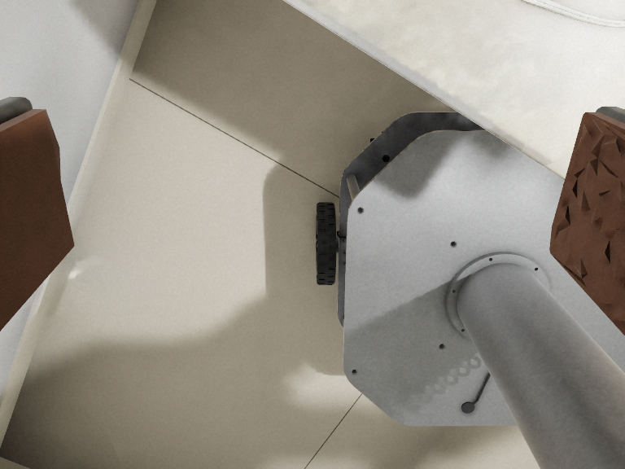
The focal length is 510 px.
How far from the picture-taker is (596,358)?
0.664 metres

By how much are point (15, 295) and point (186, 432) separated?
1.644m

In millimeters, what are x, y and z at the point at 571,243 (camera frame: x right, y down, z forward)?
(43, 1, 85)

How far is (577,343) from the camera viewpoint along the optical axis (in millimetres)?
695

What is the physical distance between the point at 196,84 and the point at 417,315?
2.347ft

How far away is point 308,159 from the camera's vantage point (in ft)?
4.107

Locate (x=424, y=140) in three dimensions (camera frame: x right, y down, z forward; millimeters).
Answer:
(188, -158, 861)

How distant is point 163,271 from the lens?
1.361 meters

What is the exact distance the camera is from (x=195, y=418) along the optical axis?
5.066 feet

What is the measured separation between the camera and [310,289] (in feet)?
4.546

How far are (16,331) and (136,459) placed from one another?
620mm

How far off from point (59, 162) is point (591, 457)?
24.41 inches

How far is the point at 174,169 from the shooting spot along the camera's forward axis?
49.53 inches

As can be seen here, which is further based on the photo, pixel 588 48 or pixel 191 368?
pixel 191 368

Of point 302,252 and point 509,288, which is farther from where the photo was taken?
point 302,252

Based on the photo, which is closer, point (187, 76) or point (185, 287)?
point (187, 76)

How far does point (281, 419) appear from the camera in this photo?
1550 mm

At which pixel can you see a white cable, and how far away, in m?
(619, 24), 0.361 m
